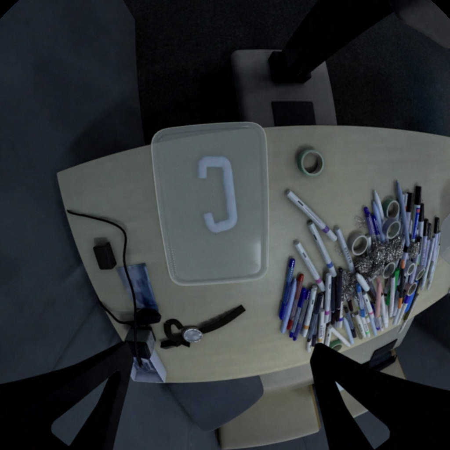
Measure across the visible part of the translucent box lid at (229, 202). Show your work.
Real span: about 17.8 cm
Opposite edges: (157, 208), (268, 199)
Span in pixels = sqrt((268 - 157)^2 + (208 - 199)^2) = 111 px
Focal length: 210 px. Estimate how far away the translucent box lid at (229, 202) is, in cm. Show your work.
Depth = focal length * real span / span in pixels = 210 * 17.8 / 111 = 33.7 cm
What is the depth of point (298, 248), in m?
0.36
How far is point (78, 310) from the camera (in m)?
0.36
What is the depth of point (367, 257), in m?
0.37
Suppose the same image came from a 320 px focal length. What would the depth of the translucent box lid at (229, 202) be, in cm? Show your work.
Depth = focal length * real span / span in pixels = 320 * 17.8 / 111 = 51.3 cm
